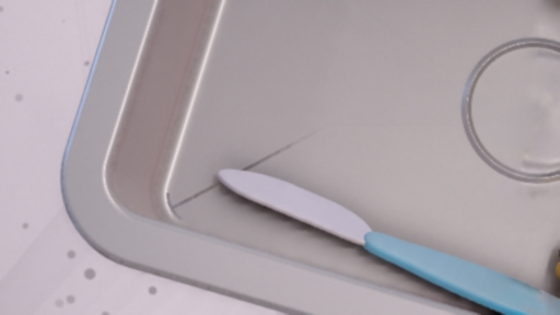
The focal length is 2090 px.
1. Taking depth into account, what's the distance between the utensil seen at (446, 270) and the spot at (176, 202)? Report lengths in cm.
Approximately 9.0 cm.
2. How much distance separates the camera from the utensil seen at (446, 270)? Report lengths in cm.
Approximately 67.0 cm.
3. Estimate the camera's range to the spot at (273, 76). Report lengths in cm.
Approximately 68.9 cm.
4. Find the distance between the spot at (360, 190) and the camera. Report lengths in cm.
Approximately 68.3 cm.
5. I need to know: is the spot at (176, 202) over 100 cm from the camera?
No.
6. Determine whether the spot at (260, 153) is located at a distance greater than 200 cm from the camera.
No.
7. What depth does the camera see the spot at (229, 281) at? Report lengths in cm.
Approximately 60.5 cm.
